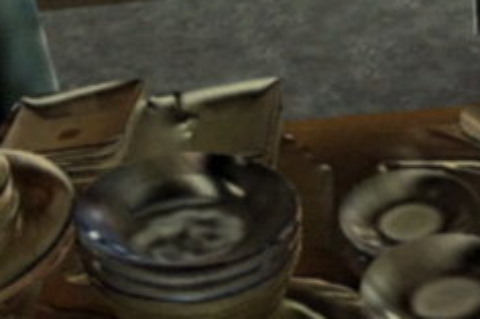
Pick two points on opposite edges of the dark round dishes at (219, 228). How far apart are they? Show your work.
Physical size ≈ 13.6 cm
Opposite edges: (73, 228), (301, 228)
Size in the image = 301 - 73 = 228 px
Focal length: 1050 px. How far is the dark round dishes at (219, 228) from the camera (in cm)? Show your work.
Distance = focal length * physical size / size in the image = 1050 * 13.6 / 228 = 62.6 cm
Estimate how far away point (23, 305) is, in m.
0.670
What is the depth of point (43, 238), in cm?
65.8
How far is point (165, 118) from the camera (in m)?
0.860
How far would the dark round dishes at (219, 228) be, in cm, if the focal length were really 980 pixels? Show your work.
Distance = focal length * physical size / size in the image = 980 * 13.6 / 228 = 58.5 cm
